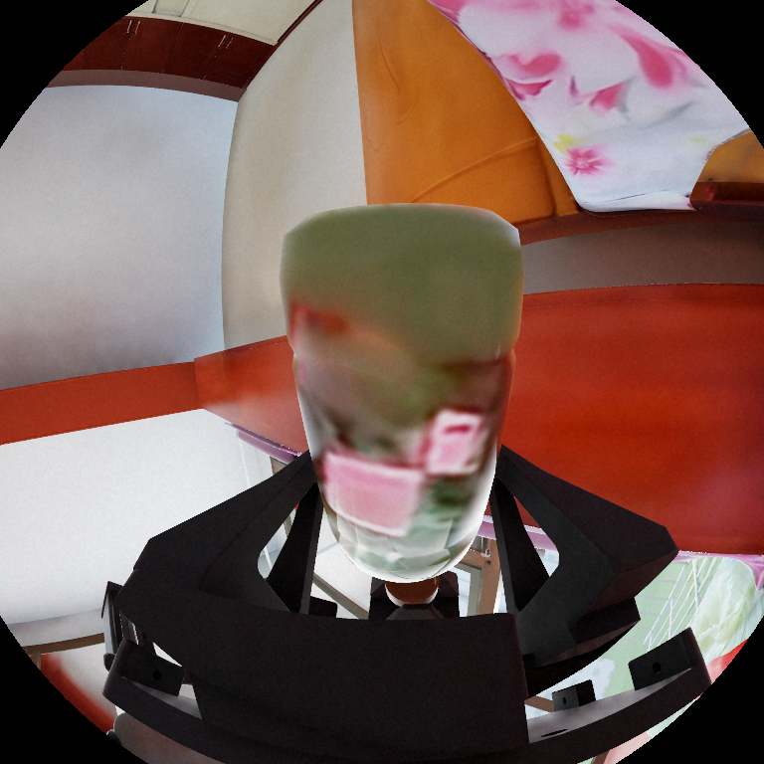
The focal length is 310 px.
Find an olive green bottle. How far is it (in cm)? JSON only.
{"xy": [376, 385], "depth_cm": 6.1}
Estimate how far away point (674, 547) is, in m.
0.033
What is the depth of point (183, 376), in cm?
151.6
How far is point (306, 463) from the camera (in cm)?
9.5
